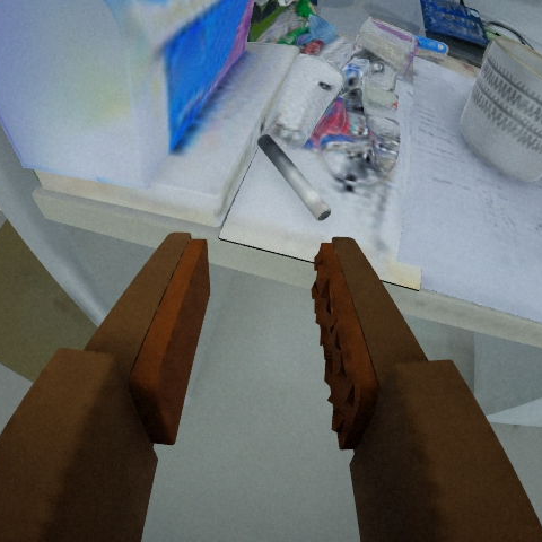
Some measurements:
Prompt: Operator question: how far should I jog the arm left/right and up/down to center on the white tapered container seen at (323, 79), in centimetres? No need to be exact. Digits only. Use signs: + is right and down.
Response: (+4, -4)

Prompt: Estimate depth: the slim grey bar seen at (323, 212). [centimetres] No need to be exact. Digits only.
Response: 16

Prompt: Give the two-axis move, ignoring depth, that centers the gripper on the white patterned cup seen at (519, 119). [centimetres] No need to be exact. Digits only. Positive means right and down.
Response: (+16, -3)

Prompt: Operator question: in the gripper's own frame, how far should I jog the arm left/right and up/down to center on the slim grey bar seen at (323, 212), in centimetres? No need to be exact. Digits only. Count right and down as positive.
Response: (+3, +3)

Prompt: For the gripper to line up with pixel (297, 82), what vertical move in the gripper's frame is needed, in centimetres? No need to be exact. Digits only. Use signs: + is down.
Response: -4

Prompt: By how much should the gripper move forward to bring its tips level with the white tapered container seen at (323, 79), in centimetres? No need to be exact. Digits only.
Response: 21

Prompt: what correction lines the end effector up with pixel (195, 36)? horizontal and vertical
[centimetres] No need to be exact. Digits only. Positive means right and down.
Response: (-3, -6)

